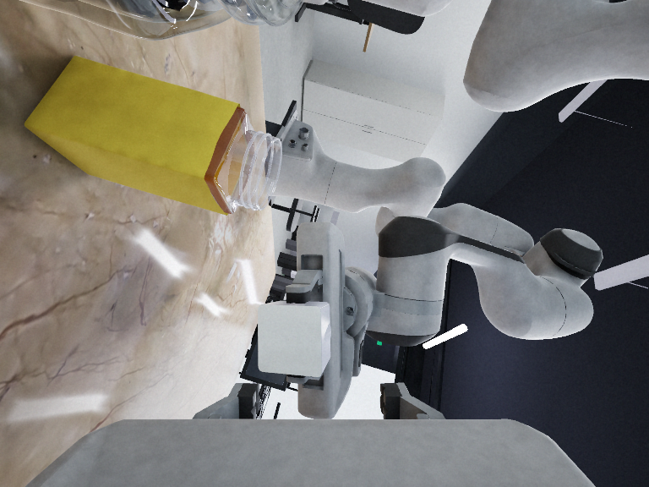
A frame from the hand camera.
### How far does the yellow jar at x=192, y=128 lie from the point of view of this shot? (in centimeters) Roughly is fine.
17cm.

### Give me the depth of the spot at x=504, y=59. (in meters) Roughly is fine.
0.33m.

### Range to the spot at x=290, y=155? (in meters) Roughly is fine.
0.65m.

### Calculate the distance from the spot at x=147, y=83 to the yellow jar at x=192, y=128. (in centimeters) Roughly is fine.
4cm.

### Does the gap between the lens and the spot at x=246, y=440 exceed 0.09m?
Yes.

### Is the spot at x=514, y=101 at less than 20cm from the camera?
No.

